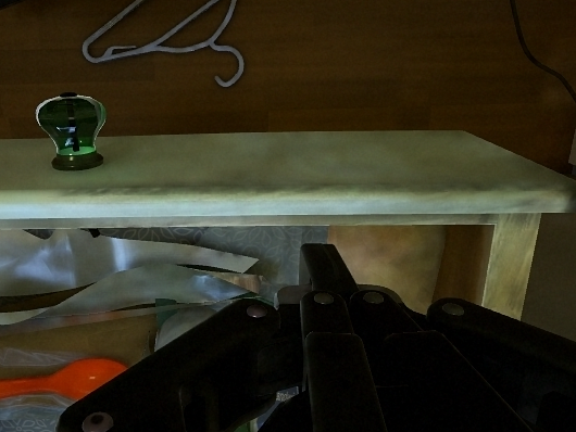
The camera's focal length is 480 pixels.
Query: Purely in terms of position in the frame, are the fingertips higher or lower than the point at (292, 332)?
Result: Higher.
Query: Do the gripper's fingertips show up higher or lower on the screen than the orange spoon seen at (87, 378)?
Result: Higher.
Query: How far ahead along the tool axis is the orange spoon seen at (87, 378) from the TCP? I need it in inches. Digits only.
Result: 4.9
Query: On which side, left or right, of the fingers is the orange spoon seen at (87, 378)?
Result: left
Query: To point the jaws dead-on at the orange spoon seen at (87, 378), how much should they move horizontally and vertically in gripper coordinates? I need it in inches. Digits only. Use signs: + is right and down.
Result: -5.0, 5.5
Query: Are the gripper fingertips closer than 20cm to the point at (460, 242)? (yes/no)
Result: Yes.
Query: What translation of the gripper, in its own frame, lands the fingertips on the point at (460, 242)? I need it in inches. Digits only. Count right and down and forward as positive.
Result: 3.6, 0.9, 3.0
